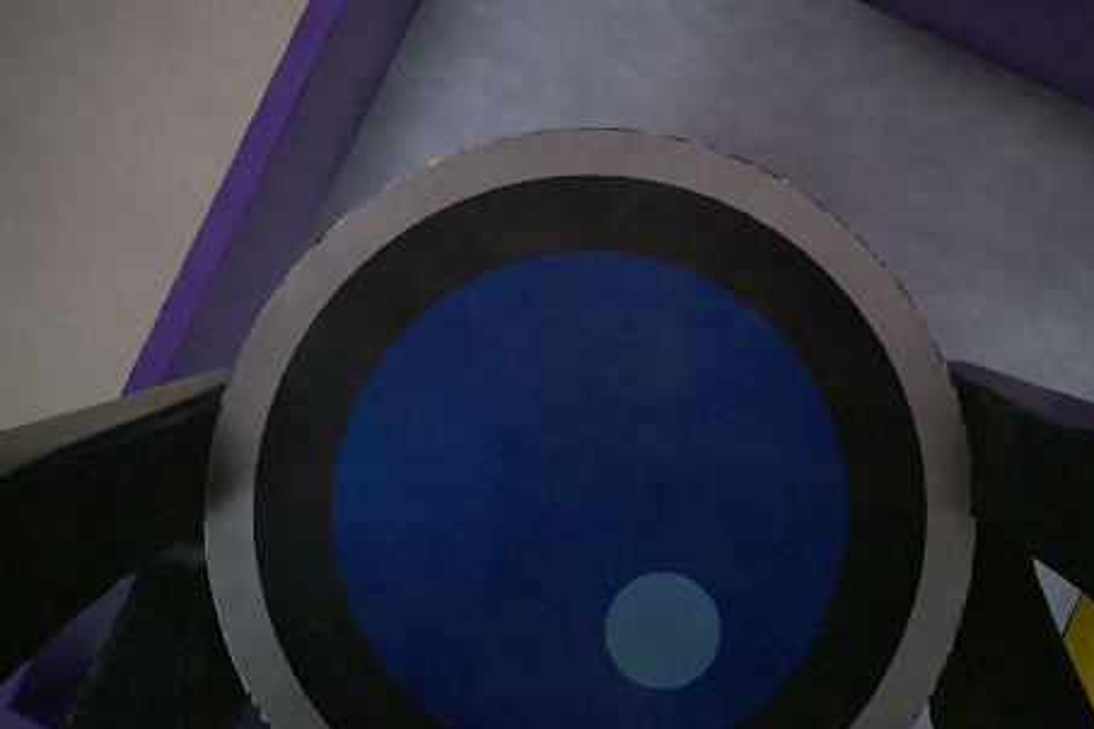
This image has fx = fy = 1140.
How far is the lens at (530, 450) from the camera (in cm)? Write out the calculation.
Physical span ≈ 5.3 cm
Endpoints: (210, 450), (970, 450)
Span in pixels = 970 - 210 = 760 px
Depth = focal length * physical span / span in pixels = 1140 * 5.3 / 760 = 8.0 cm
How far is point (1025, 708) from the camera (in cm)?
7.9
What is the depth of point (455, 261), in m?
0.080
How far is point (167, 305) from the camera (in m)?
0.128
